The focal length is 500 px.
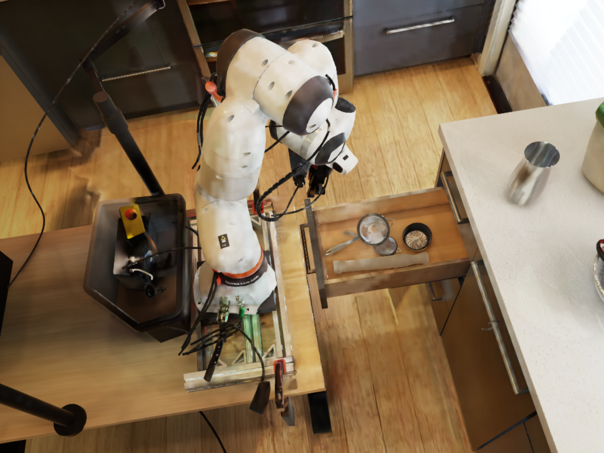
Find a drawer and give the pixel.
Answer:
(418,46)

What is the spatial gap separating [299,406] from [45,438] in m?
1.016

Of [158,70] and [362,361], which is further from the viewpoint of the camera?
[158,70]

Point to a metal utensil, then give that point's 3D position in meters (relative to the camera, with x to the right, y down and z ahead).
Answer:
(378, 235), at (0.246, 0.027, 1.603)

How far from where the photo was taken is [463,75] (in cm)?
275.7

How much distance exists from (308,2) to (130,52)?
2.816 ft

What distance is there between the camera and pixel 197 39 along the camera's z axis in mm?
2261

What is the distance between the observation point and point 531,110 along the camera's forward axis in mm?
1415

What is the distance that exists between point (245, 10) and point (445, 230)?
4.318 feet

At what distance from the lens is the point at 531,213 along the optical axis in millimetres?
1248

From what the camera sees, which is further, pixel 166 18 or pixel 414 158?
pixel 414 158

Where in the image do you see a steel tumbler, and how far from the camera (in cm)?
[535,169], 114.2 cm

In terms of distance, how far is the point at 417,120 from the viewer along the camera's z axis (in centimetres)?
262.6

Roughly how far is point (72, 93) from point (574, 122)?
7.259ft

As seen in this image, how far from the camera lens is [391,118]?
2.650 metres

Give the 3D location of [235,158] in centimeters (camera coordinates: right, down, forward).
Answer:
(-11.2, -11.5, 84.5)

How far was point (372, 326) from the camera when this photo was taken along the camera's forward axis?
2.084 meters

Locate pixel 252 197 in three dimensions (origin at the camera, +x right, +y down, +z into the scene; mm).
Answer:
(-243, -144, 2477)

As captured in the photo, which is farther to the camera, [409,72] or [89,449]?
[409,72]

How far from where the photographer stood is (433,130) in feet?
8.464
